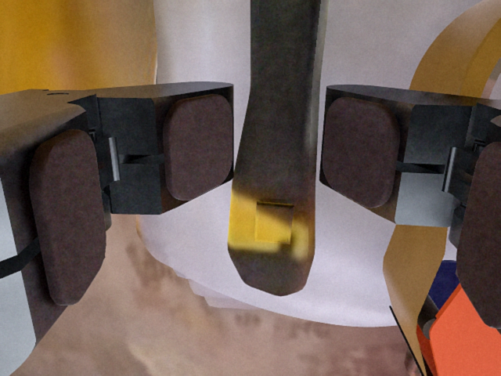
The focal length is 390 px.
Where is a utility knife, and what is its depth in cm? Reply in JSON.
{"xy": [294, 57], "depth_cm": 13.0}
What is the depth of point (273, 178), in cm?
14.5
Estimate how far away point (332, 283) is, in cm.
21.3
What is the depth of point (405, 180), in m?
0.105
